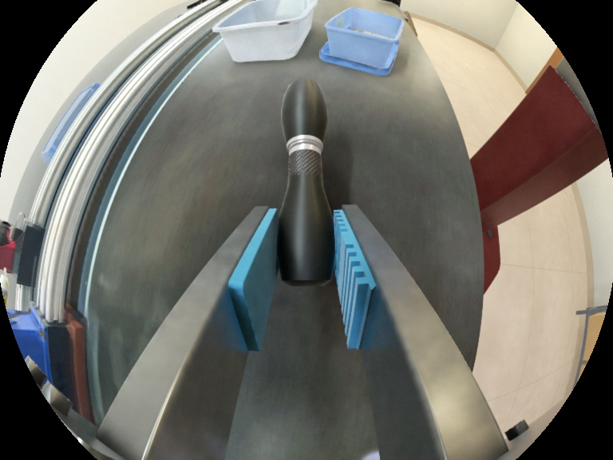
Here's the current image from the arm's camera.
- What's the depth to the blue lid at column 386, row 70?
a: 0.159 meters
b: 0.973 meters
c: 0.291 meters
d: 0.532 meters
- a
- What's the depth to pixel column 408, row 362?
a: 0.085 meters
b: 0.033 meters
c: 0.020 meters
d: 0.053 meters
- c
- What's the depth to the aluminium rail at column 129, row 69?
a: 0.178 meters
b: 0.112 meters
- a
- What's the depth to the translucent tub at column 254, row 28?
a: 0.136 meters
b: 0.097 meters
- a
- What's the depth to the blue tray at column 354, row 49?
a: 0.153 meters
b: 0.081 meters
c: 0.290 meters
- a
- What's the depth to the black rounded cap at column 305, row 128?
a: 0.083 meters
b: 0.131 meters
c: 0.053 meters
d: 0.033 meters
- a
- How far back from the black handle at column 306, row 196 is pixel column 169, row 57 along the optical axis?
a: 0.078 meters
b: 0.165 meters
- a
